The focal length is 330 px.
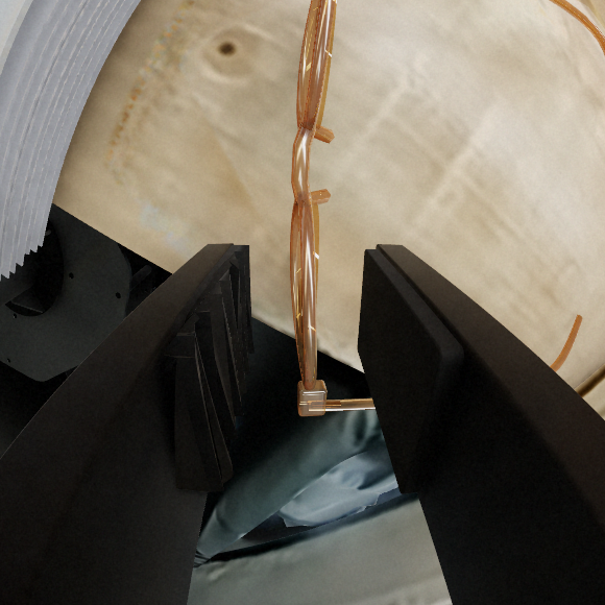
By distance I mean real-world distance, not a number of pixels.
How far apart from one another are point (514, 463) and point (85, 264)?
66.1 centimetres

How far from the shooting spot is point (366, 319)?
73 millimetres

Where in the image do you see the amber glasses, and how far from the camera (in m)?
[306,214], 0.071 m

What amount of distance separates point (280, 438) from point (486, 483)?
0.496 ft

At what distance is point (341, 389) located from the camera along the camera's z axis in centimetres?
15.0

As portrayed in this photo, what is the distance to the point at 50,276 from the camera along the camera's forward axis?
51.9 centimetres

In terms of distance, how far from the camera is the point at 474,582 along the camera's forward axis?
0.02 meters

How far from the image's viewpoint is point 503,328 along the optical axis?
3.6cm

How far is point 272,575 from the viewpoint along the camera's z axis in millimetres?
155

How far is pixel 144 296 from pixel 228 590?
682 millimetres

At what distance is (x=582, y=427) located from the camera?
1.9 cm

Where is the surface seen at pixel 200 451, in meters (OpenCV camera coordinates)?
(-0.014, 0.020, 0.040)

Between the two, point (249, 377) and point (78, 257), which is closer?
point (249, 377)

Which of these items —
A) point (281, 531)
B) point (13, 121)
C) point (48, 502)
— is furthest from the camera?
point (281, 531)

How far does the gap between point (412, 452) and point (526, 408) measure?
0.071ft

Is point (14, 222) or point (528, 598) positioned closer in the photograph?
point (528, 598)

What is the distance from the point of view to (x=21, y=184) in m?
0.07

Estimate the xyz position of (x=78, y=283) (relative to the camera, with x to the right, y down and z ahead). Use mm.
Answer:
(-427, -34, 539)
